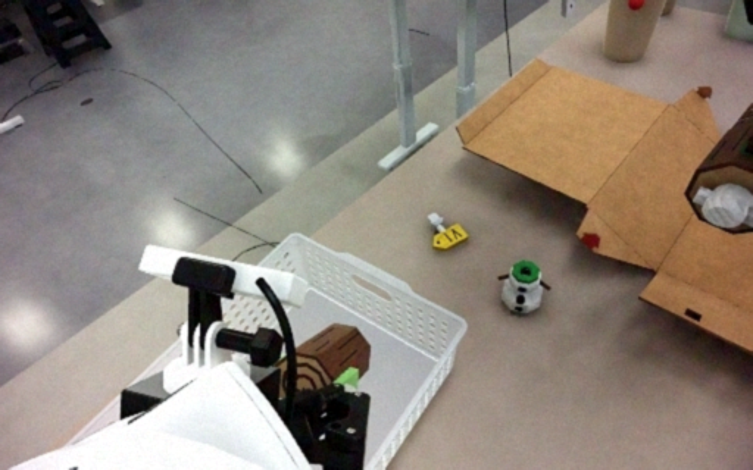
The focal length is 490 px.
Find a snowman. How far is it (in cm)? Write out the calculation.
Pixel: (527, 297)
Opposite edges: (504, 302), (541, 274)
Size in the image = √((541 - 504)² + (302 - 274)²) = 46 px
True size ≈ 4.8 cm
Depth = focal length · true size / size in the image = 490 · 4.8 / 46 = 51.1 cm
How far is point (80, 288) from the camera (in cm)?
185.5
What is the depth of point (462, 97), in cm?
172.3
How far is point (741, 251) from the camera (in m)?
0.525
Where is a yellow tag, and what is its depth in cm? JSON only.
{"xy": [453, 232], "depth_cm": 58.2}
